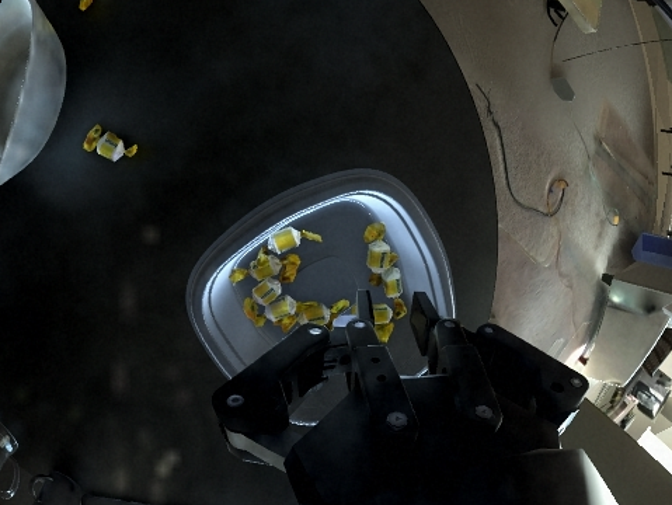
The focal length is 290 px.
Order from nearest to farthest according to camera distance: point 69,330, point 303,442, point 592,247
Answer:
point 303,442
point 69,330
point 592,247

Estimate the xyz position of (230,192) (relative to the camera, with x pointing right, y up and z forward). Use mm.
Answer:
(-77, 44, 201)

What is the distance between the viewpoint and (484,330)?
113mm

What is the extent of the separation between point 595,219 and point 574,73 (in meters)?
0.887

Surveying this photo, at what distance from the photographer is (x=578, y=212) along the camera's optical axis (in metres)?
1.240

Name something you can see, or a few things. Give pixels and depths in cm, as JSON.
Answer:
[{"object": "sweet", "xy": [378, 248], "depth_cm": 22.1}]

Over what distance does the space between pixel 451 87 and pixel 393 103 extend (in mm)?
58

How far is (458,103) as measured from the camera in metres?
0.212

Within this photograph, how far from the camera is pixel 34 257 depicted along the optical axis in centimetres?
17.3

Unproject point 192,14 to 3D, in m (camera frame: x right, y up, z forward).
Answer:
(-0.110, 0.182, 0.152)

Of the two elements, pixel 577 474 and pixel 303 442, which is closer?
pixel 577 474

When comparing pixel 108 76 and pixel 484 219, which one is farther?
pixel 484 219

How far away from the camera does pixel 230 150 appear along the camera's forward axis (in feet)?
0.632

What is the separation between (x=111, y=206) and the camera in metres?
0.183

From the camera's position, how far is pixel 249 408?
2.86 inches

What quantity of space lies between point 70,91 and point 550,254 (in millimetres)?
1772

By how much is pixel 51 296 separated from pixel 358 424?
0.309 m

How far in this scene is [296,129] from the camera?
7.77 inches
